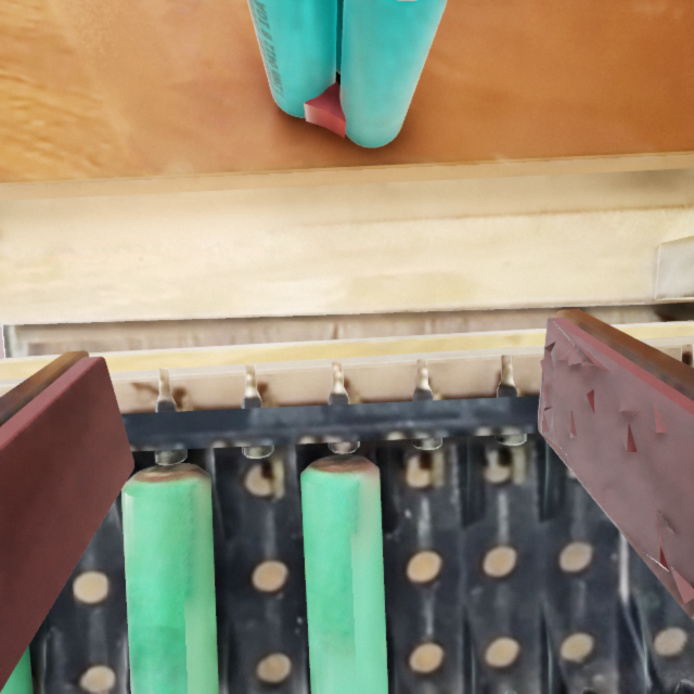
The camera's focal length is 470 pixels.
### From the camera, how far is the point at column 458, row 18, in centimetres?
Approximately 14 centimetres

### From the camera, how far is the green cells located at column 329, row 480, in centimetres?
Approximately 11 centimetres

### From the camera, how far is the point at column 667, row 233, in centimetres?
Approximately 18 centimetres

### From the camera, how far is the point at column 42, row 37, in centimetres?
Approximately 13 centimetres

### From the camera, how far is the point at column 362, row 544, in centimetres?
Approximately 11 centimetres

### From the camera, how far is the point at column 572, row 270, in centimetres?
Approximately 18 centimetres

